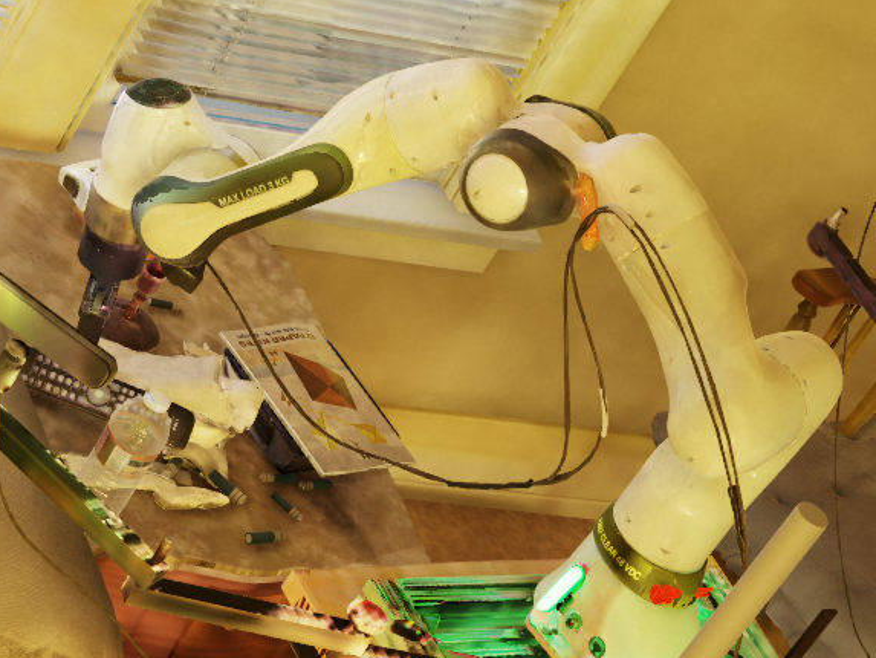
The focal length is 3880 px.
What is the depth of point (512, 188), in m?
3.858
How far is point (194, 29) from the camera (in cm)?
476.0
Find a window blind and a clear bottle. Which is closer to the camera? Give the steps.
Window blind: at (433, 16), depth: about 487.8 cm
Clear bottle: at (135, 427), depth: about 412.4 cm
Depths: 412.4 < 487.8
Closer: clear bottle
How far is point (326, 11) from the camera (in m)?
4.805
